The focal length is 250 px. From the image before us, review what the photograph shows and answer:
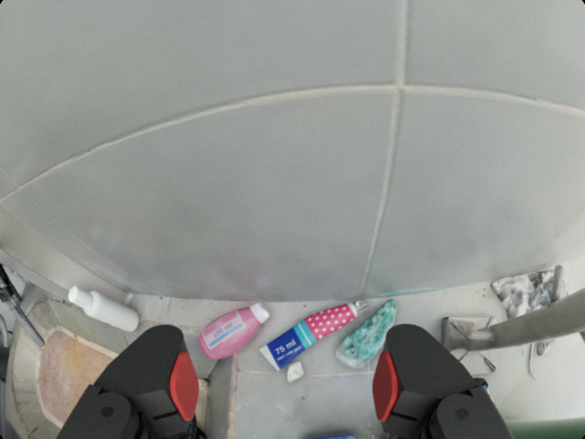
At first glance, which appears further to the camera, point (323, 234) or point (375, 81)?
point (323, 234)

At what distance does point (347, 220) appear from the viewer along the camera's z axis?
0.184 metres

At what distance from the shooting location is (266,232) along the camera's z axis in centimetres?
20.1

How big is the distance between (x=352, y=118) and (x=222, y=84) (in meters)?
0.062

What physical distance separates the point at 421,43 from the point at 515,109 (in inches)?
2.80

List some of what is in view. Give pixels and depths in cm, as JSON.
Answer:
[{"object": "white bottle", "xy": [123, 318], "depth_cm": 35.1}, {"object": "pink bottle", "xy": [226, 338], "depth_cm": 32.4}, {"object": "toothpaste tube", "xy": [317, 330], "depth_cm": 32.9}, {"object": "wooden peg stand", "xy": [475, 354], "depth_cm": 25.2}]

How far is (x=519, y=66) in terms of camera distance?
68 millimetres

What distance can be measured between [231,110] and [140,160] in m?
0.073

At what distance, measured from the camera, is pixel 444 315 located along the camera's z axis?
31.7cm

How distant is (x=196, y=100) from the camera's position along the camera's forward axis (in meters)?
0.103

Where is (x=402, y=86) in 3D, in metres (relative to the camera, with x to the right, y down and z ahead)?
(0.049, -0.059, 0.093)

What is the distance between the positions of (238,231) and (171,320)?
1.017 ft

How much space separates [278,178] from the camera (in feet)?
0.488

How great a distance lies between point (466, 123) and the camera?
103 mm

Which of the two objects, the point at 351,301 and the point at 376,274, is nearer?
the point at 376,274

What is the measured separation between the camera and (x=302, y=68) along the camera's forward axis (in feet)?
0.299

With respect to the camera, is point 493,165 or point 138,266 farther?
point 138,266

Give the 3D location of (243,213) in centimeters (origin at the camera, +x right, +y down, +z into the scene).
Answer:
(-3.6, -0.4, 18.0)
